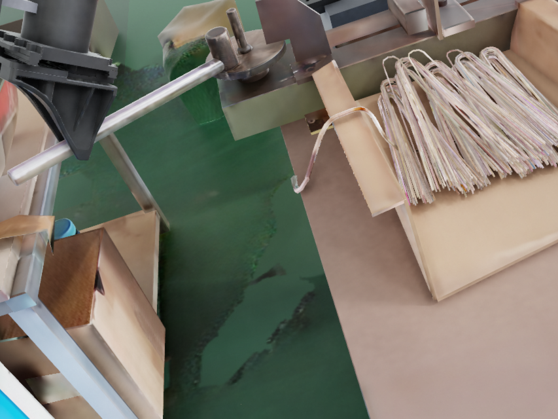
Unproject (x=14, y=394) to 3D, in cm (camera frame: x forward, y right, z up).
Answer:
(95.7, -39.0, -27.3)

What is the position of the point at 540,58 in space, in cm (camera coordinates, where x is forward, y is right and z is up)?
(67.2, 27.4, 15.8)

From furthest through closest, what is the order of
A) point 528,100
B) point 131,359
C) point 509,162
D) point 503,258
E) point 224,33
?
point 131,359 → point 224,33 → point 528,100 → point 509,162 → point 503,258

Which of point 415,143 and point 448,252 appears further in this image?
point 415,143

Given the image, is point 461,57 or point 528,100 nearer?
point 528,100

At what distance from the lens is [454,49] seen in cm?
72.0

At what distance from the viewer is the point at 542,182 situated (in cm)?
55.7

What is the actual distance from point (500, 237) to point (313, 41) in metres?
0.33

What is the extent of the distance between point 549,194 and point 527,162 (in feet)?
0.12

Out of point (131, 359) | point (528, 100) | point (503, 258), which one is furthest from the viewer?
point (131, 359)

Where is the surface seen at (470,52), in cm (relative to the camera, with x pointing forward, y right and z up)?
(72.5, 21.6, 17.8)

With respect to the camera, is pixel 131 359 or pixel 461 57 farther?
pixel 131 359

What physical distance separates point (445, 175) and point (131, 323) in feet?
2.59

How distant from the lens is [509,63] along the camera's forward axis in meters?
0.67

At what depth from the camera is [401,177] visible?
23.72 inches

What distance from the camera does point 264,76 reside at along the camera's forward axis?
29.35 inches

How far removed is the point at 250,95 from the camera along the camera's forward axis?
2.372ft

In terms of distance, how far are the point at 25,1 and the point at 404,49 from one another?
15.35 inches

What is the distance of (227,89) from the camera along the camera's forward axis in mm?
748

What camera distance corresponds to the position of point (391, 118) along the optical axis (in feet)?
2.16

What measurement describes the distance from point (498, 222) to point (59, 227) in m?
1.05

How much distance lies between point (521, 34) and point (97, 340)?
762mm

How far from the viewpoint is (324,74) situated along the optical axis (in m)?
0.69
